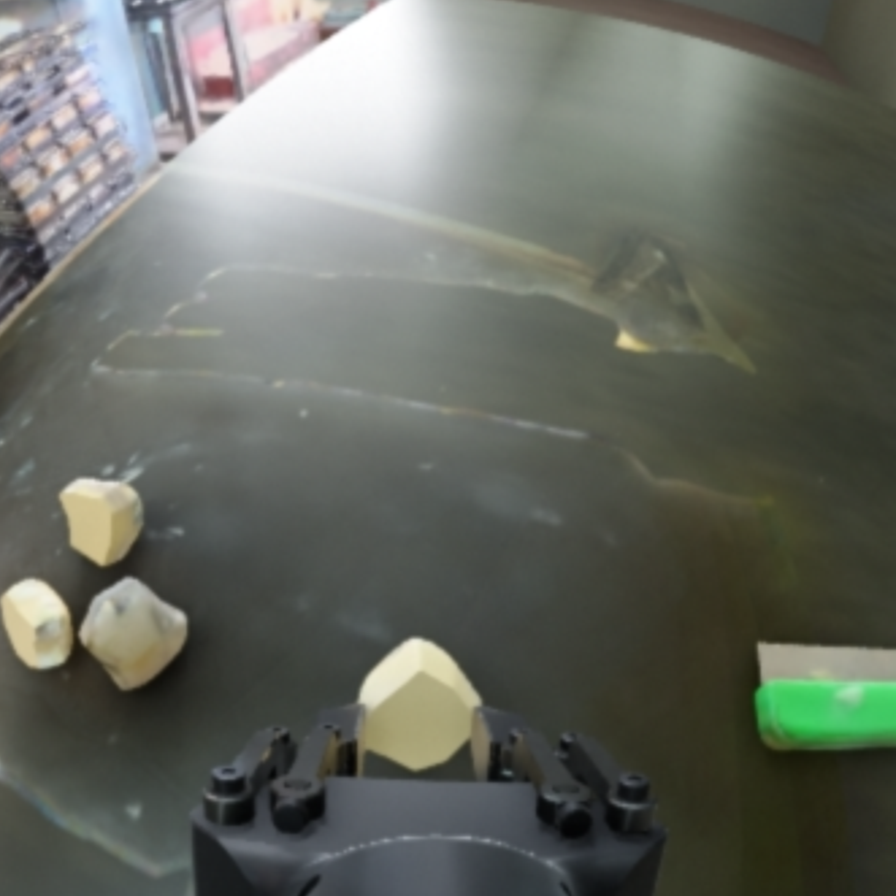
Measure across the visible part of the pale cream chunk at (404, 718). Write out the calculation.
Actual size ≈ 4.0 cm
Edges: (373, 750), (457, 667)
Apparent size = √((457 - 373)² + (750 - 667)²) = 118 px
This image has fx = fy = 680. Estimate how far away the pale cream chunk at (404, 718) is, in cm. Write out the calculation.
Depth = focal length × actual size / apparent size = 680 × 4.0 / 118 = 23.1 cm
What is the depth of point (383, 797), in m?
0.133
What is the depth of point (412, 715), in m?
0.216
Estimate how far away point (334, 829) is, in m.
0.118
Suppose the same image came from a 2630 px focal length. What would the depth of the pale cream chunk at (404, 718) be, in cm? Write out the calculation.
Depth = focal length × actual size / apparent size = 2630 × 4.0 / 118 = 89.2 cm
